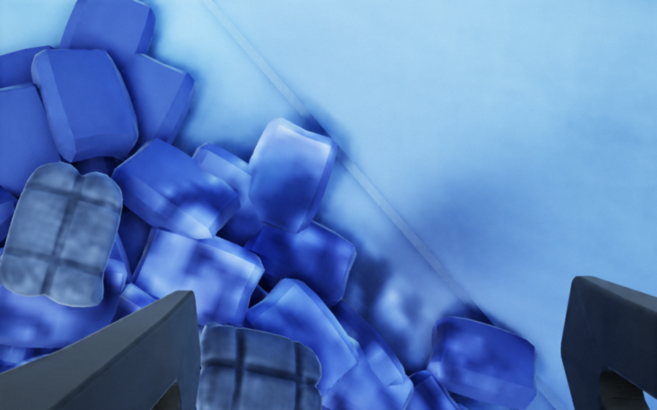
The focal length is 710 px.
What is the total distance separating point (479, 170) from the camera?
26.4 centimetres

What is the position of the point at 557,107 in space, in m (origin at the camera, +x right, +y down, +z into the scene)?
(0.070, -0.030, 0.215)

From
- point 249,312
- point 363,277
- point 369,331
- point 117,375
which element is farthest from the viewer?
point 363,277

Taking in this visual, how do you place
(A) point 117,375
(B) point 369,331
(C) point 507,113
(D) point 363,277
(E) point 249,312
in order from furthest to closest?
(D) point 363,277 → (B) point 369,331 → (E) point 249,312 → (C) point 507,113 → (A) point 117,375

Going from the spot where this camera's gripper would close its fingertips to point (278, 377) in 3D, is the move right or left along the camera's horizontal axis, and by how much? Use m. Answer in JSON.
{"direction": "left", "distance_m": 0.026}

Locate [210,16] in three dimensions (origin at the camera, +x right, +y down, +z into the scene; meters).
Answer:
(-0.056, -0.090, 0.337)

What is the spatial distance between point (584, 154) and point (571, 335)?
0.128 meters

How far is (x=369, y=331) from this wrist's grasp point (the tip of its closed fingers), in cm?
19.9

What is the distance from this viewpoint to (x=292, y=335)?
0.917ft

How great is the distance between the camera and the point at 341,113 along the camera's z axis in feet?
1.030

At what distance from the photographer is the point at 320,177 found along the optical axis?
0.302 meters

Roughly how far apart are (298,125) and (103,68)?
0.092 m

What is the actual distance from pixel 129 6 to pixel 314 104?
0.302ft

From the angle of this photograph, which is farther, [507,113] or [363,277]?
[363,277]

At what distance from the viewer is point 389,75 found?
0.880ft

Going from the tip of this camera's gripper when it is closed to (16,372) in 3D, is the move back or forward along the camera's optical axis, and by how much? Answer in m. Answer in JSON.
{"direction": "back", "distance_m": 0.042}

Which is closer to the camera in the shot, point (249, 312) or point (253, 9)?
point (249, 312)

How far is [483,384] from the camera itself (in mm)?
303

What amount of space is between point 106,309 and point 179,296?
0.565ft

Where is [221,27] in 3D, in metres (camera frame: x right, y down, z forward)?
(-0.051, -0.085, 0.337)

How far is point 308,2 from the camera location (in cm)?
27.7

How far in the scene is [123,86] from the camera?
296 millimetres

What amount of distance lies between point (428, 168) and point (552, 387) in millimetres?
127

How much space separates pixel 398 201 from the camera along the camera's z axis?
327 mm

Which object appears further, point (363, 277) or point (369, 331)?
point (363, 277)

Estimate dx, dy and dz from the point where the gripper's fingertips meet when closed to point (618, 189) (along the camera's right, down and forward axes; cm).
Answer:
(8.2, -2.3, 11.0)

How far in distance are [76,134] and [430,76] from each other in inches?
5.39
